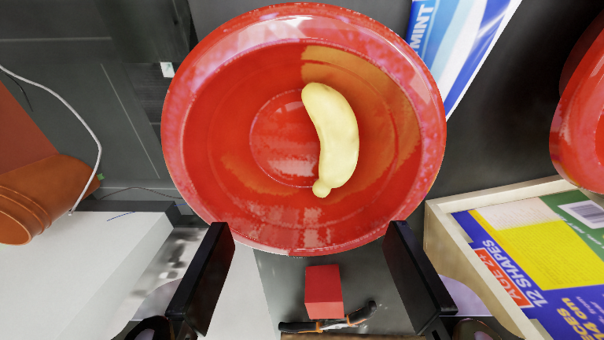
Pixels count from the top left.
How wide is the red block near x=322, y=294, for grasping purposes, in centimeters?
4.6 cm
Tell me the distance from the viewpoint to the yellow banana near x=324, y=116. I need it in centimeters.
12.7 cm
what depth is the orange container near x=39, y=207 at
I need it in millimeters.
856 mm
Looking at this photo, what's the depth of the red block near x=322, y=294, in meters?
0.237 m
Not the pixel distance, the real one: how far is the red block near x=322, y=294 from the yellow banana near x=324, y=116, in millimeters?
222 mm
